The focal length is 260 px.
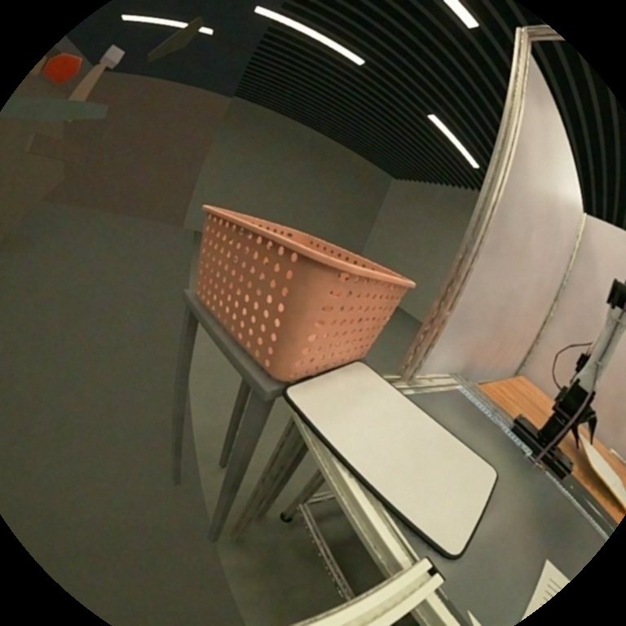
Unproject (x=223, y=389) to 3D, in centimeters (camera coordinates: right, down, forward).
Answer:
(-49.0, 41.8, 130.8)

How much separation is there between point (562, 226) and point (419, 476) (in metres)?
1.052

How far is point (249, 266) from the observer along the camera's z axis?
1.047ft

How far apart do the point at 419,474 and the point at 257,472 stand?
2.984 feet

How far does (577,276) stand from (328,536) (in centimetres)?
161.2

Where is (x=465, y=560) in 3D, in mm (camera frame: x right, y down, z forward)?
(145, 236, 130)

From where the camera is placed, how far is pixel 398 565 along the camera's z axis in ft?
0.427

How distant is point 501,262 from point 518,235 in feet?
0.331

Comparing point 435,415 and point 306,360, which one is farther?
point 435,415

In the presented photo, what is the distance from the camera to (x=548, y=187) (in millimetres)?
463

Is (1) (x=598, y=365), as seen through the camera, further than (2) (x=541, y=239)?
No

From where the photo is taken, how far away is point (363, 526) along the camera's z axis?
0.181 meters

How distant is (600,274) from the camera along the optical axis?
25.56 inches

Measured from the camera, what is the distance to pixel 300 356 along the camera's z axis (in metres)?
0.301

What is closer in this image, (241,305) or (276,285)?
(276,285)

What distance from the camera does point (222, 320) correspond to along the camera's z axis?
0.384 m

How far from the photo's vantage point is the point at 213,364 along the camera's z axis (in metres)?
1.459
